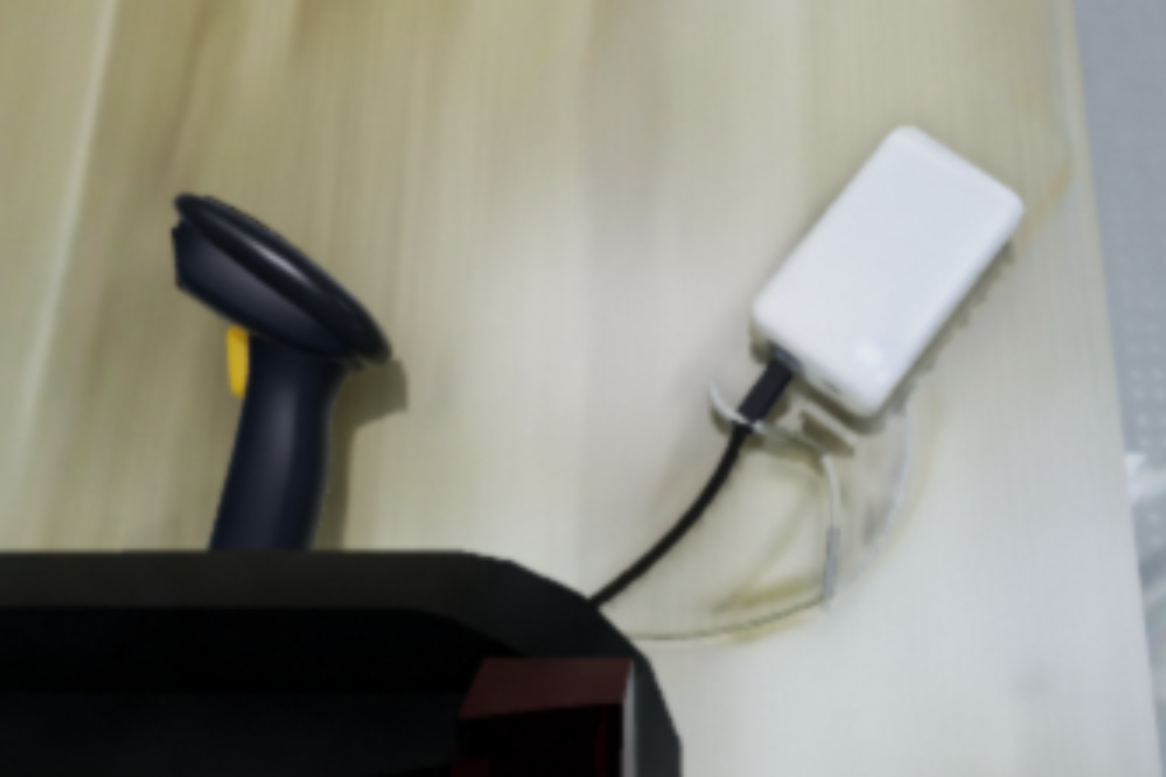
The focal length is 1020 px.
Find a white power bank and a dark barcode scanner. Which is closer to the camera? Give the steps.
White power bank: pixel (898, 246), depth ≈ 41.6 cm
Dark barcode scanner: pixel (278, 495), depth ≈ 36.9 cm
Depths: 36.9 < 41.6
Closer: dark barcode scanner
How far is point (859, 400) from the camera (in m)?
0.401
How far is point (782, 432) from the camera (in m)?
0.406
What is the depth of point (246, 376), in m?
0.383
